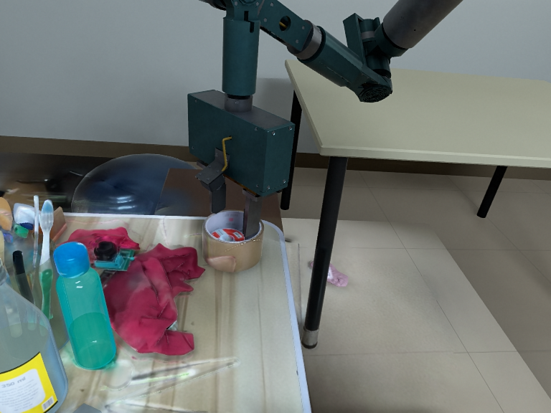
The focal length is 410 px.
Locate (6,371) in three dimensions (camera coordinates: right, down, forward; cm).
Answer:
(-21.4, 13.2, 32.4)

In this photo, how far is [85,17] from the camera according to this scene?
205.5 centimetres

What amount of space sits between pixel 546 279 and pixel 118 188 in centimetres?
187.5

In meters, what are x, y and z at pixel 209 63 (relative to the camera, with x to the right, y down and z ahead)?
(-0.357, -0.779, 2.216)

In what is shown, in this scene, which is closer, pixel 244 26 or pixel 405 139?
pixel 244 26

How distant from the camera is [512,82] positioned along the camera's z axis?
6.079ft

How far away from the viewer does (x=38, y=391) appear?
0.354 m

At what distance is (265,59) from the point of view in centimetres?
222.6

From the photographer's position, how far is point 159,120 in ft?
7.752

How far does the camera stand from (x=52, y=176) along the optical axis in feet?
7.212

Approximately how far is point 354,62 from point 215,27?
1739 millimetres

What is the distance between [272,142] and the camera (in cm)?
45.0

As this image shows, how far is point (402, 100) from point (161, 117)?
1458mm

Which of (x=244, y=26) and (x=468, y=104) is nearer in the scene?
(x=244, y=26)

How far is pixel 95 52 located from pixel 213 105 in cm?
199.4

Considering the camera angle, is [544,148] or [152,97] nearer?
[544,148]

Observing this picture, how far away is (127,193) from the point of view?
1498 millimetres
